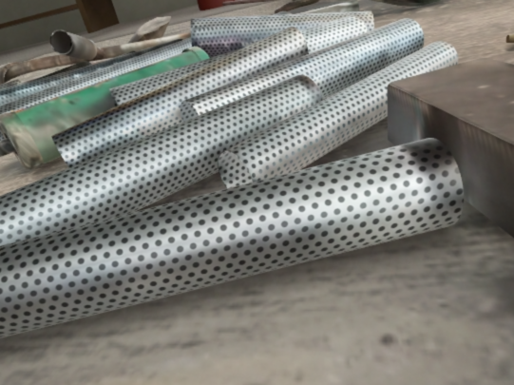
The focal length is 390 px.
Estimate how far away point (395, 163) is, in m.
0.16
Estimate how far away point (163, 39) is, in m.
0.76
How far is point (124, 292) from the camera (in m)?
0.16
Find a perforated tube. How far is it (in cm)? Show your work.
Location: (12, 293)
Edge pixels: (153, 207), (175, 294)
Size in the image = sqrt((175 - 153)^2 + (294 - 207)^2) = 90 px
True size: about 3.9 cm
Distance = focal length * true size / size in the image = 390 * 3.9 / 90 = 16.9 cm
